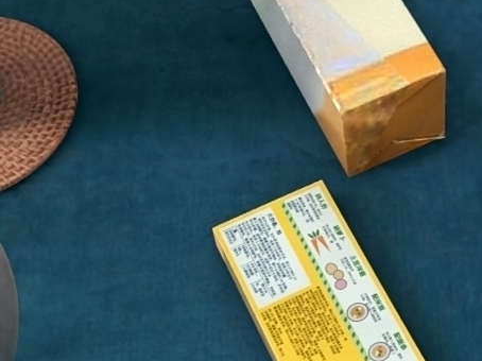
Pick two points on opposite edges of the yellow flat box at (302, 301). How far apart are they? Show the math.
Physical size ≈ 7.6 cm
Edges: (256, 324), (371, 268)
Size in the image = √((371 - 256)² + (324 - 268)²) = 128 px
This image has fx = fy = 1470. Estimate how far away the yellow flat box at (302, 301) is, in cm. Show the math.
Depth = focal length × physical size / size in the image = 1470 × 7.6 / 128 = 87.3 cm
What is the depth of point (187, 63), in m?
1.015
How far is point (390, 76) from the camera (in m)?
0.913
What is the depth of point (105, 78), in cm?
101.0
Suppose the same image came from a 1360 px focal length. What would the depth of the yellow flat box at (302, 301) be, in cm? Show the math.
Depth = focal length × physical size / size in the image = 1360 × 7.6 / 128 = 80.8 cm
